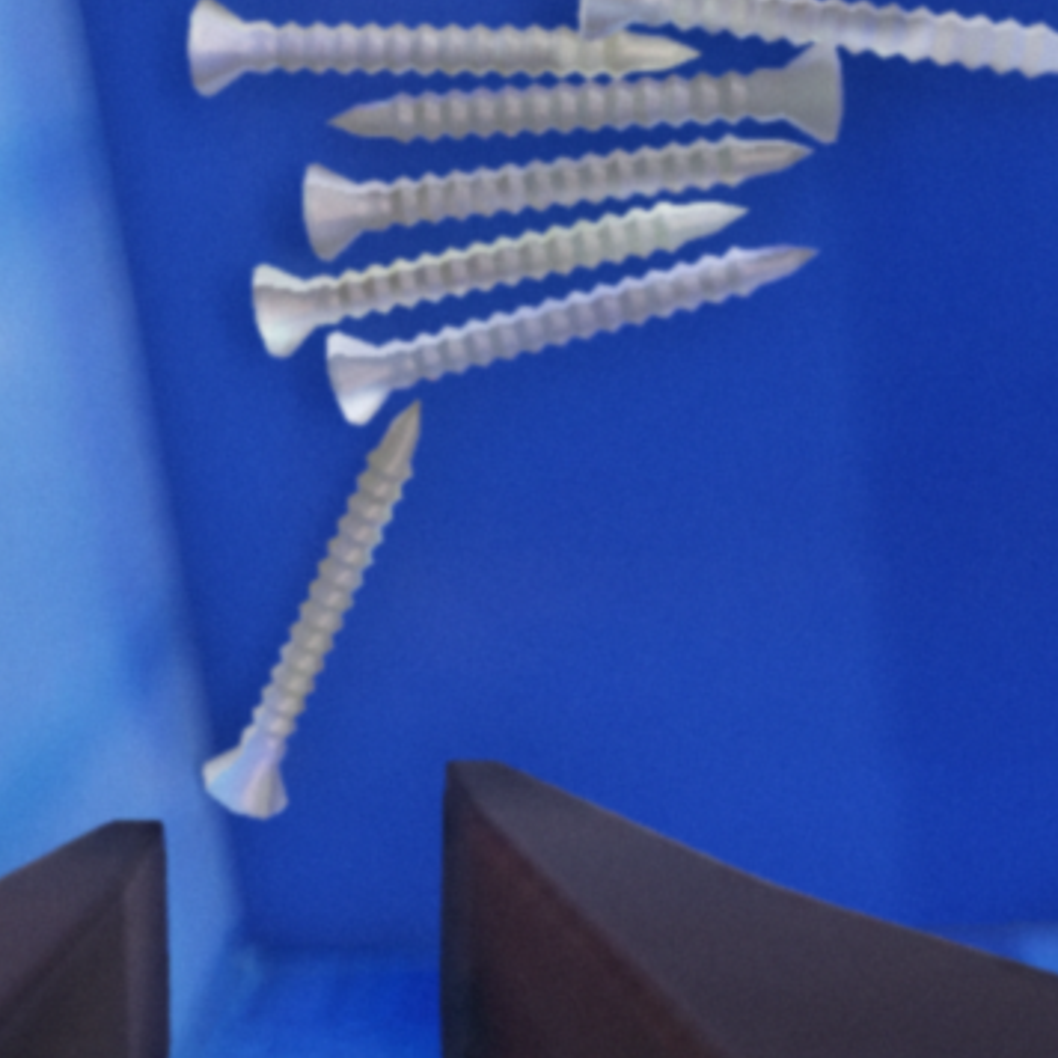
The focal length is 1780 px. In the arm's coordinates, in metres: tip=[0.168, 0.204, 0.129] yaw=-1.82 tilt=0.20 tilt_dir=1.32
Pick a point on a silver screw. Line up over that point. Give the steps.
Silver screw: pixel (242, 792)
Going straight down, the gripper lands at: (405, 644)
Offset right in the picture ≈ -0.010 m
Offset up in the picture ≈ -0.009 m
Picture right, in the arm's axes = (cos(yaw), sin(yaw)) = (cos(-1.82), sin(-1.82)) = (-0.247, -0.969)
Picture up, in the arm's axes = (-sin(yaw), cos(yaw)) = (0.969, -0.247)
Move = offset right × picture right + offset up × picture up = -0.010 × (-0.247, -0.969) + (-0.009) × (0.969, -0.247) = (-0.006, 0.012) m
New position = tip + move = (0.168, 0.204) + (-0.006, 0.012) = (0.162, 0.216) m
Distance to move = √((-0.006)² + 0.012²) = 0.013 m
Lined up already (within 0.02 m)? 0.013 < 0.02, so yes
